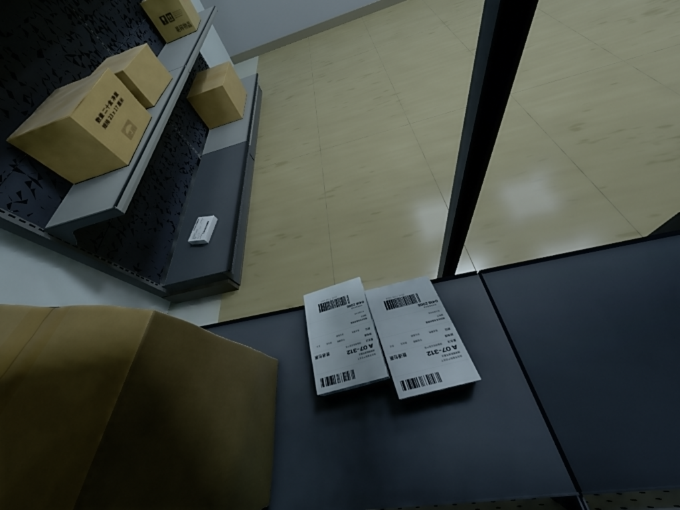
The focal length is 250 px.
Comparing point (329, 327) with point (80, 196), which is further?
point (80, 196)

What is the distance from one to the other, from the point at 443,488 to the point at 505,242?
1032 mm

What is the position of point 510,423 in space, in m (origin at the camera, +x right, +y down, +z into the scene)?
(0.212, 0.209, 0.315)

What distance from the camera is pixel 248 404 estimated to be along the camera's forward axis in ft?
1.023

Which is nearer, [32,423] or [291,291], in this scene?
[32,423]

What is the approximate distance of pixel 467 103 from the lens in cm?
40.9

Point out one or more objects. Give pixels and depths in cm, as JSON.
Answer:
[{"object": "cardboard carton", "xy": [80, 116], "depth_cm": 78.2}, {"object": "white box", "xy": [357, 365], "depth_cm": 36.1}]

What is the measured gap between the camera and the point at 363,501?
0.313m

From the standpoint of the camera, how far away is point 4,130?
2.651 feet

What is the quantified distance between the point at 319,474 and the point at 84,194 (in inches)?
44.92

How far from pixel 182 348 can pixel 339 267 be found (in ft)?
3.333

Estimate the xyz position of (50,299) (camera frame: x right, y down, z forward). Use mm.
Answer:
(-1024, 156, 898)

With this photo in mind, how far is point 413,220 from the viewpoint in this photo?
1.254 m

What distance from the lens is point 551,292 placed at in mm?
377

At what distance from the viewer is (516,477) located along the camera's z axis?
0.954 feet

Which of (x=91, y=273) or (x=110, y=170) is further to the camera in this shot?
(x=91, y=273)

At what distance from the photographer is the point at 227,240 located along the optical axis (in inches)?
50.33

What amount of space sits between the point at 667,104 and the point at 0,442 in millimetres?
2258
